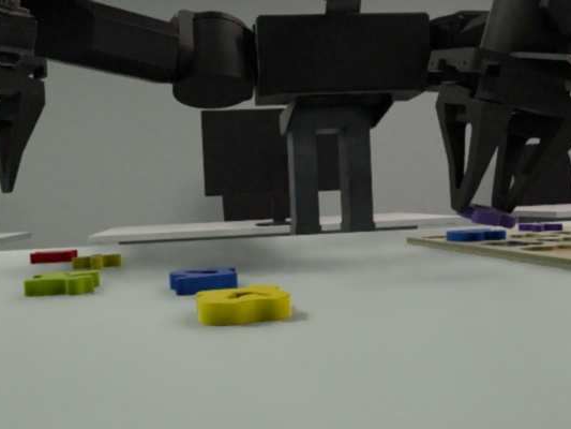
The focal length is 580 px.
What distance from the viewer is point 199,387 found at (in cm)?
13.6

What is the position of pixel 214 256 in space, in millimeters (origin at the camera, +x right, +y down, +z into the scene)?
(-55, 33, 450)

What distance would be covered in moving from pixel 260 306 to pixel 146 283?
130 millimetres

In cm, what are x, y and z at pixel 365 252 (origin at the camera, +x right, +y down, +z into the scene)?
(5.9, 2.8, 43.2)

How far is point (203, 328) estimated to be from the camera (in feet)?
0.654

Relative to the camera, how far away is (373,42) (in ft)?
2.872

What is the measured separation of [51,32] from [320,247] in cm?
49.2

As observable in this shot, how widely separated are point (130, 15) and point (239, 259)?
501 mm

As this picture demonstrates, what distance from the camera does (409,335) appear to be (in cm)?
17.9

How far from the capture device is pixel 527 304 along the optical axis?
0.219 m

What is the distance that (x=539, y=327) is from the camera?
0.597ft

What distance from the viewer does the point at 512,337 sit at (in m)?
0.172

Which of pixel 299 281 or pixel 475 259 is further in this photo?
pixel 475 259

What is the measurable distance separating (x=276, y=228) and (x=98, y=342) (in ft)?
6.914

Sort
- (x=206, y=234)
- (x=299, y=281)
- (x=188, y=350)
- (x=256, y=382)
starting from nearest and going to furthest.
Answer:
(x=256, y=382) < (x=188, y=350) < (x=299, y=281) < (x=206, y=234)

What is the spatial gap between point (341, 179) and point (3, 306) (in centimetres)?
84.3

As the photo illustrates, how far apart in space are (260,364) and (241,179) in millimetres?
2256

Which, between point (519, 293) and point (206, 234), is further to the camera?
point (206, 234)

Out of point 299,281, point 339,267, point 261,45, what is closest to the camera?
point 299,281

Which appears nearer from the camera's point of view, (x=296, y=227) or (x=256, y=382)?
(x=256, y=382)

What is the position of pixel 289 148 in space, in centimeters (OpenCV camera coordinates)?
(0.7, -11.7, 103.6)

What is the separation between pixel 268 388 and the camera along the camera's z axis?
134mm

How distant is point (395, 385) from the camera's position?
0.436 feet
